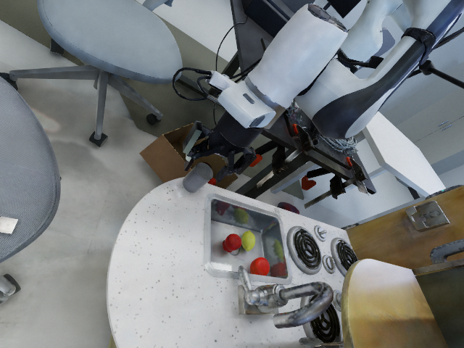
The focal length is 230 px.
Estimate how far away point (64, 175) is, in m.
0.908
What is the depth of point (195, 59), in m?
1.974
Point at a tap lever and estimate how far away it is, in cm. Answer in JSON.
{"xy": [254, 299], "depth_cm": 41.9}
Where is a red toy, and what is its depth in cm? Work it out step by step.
Pixel: (231, 243)
Opposite edges: (224, 250), (239, 236)
Apparent size = sqrt((239 - 224)**2 + (250 - 236)**2) = 21 px
Real size ~ 5.0 cm
Depth = focal length * real size / apparent size = 230 * 5.0 / 21 = 54.8 cm
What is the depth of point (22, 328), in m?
0.648
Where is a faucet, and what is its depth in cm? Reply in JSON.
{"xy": [303, 313], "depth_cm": 31.3}
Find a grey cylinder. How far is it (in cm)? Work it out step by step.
Pixel: (197, 175)
Opposite edges: (186, 189), (209, 166)
Apparent size = sqrt((209 - 186)**2 + (189 - 166)**2) = 33 px
Real size ~ 7.3 cm
Depth = focal length * real size / apparent size = 230 * 7.3 / 33 = 50.9 cm
